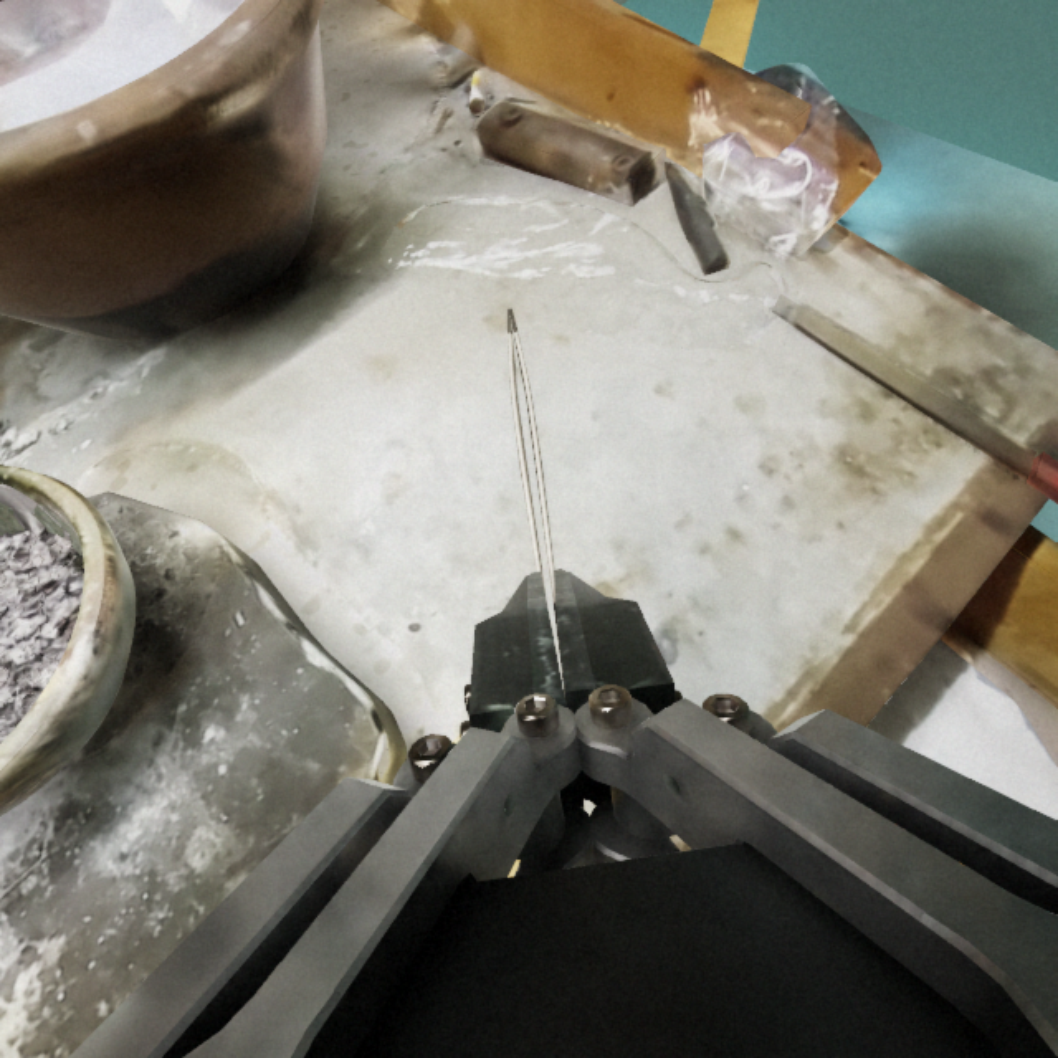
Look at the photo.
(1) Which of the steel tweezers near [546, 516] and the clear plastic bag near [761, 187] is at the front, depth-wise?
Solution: The steel tweezers is in front.
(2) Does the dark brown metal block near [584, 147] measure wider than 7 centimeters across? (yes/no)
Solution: No.
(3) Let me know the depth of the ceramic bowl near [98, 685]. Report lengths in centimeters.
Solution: Maybe 13.7 centimeters.
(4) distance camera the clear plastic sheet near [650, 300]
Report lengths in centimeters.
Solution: The clear plastic sheet near [650, 300] sits about 25.6 centimeters away.
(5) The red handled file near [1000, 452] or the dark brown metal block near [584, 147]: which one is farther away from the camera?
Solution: The dark brown metal block is the more distant one.
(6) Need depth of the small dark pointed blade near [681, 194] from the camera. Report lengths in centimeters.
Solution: The camera is 28.7 centimeters from the small dark pointed blade near [681, 194].
